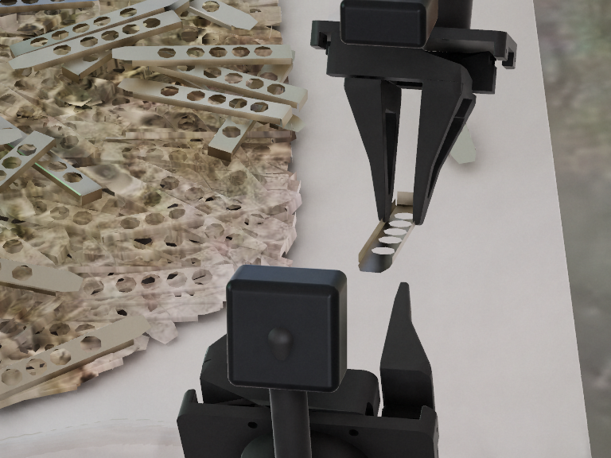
The perforated metal bar at pixel (216, 144) is at a depth of 1.22 meters.
The estimated depth of the metal bracket at pixel (371, 258) from the camera is 0.96 meters.
The spot at pixel (544, 222) lies at roughly 1.17 meters from the camera.
The camera is separated from the spot at pixel (35, 401) by 1.09 meters.
